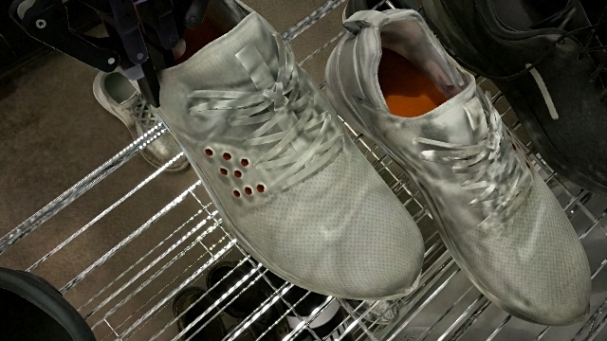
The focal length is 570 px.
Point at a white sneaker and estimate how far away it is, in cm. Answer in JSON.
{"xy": [330, 229], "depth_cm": 39.5}
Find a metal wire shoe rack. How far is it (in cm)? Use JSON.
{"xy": [424, 285], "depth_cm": 123.9}
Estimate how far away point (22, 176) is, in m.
1.32
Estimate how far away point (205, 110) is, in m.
0.37
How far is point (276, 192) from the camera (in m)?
0.39
